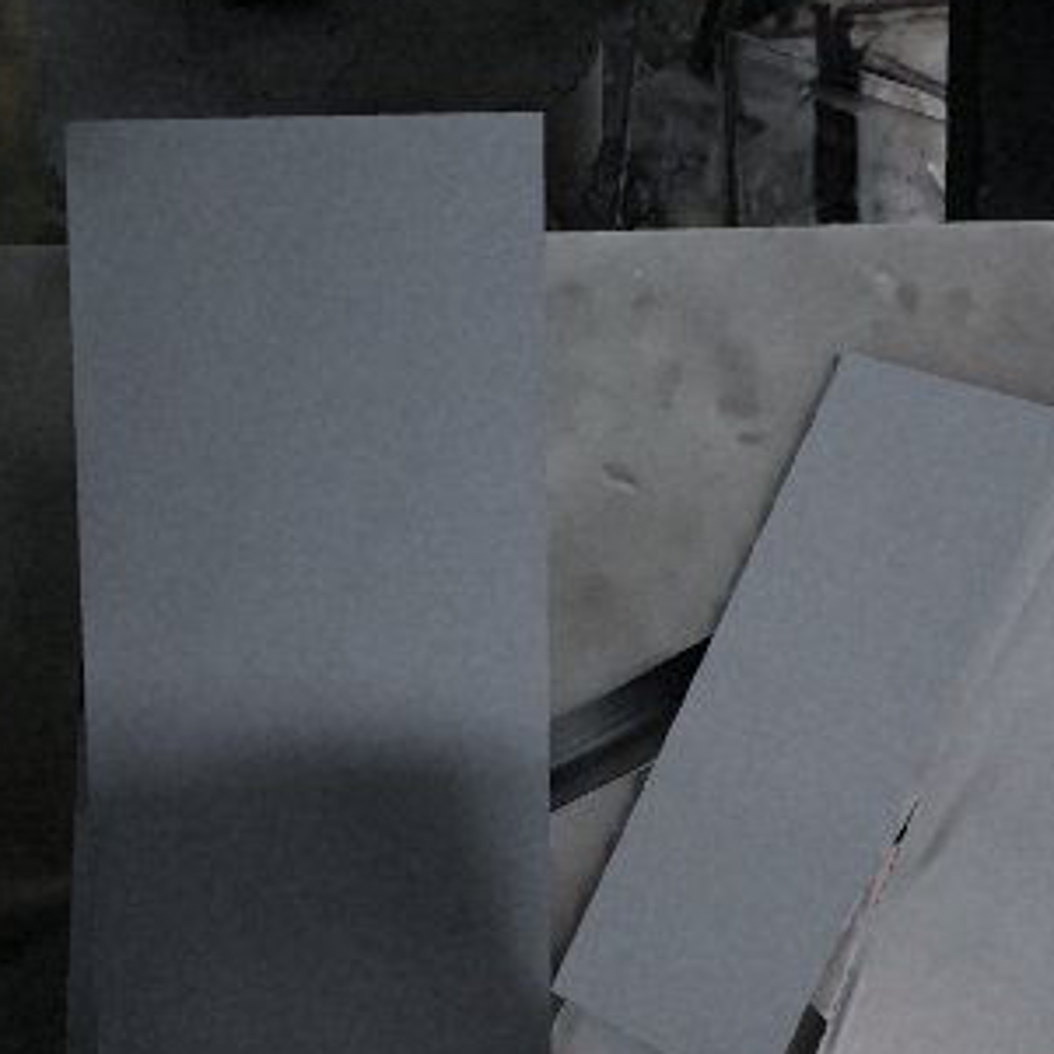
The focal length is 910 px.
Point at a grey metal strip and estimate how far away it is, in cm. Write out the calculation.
Position in the image: (264, 1017)
Edges: (91, 908), (548, 898)
Span in pixels = √((548 - 91)² + (908 - 898)²) = 457 px
True span ≈ 3.6 cm
Distance = focal length × true span / span in pixels = 910 × 3.6 / 457 = 7.2 cm
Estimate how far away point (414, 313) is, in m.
0.069
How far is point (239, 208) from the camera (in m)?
0.069
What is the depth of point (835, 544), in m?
0.218
